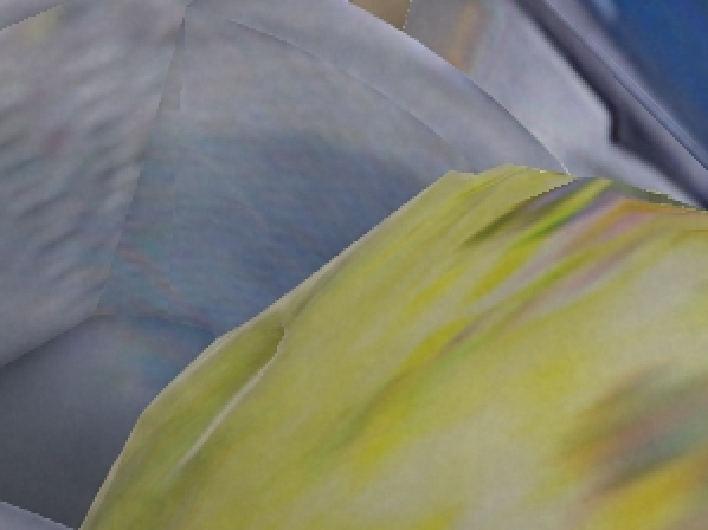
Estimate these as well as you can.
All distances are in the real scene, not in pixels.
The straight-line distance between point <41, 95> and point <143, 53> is 3.0 centimeters.
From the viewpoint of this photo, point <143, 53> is 25.6 centimeters away.
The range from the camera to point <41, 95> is 24.4 centimeters.
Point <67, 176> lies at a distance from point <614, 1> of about 28.9 centimeters.
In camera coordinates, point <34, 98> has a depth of 24.3 centimeters.
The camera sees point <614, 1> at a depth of 44.9 centimeters.
